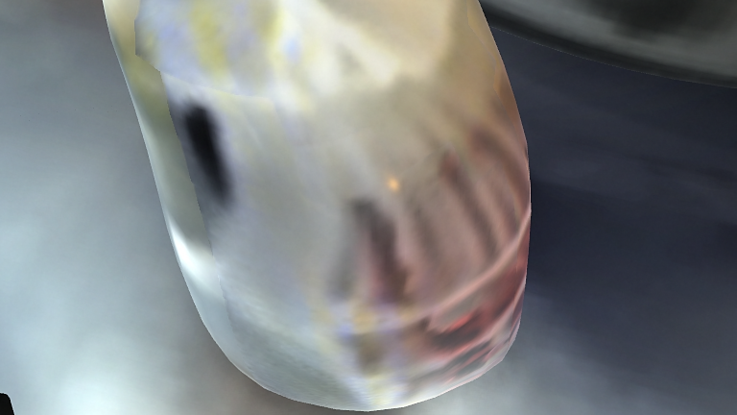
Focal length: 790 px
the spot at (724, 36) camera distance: 0.171 m.
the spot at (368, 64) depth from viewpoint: 0.109 m.
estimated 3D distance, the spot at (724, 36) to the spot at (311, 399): 0.116 m.
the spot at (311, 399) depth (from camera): 0.159 m.
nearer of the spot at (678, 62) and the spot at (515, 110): The spot at (515, 110).
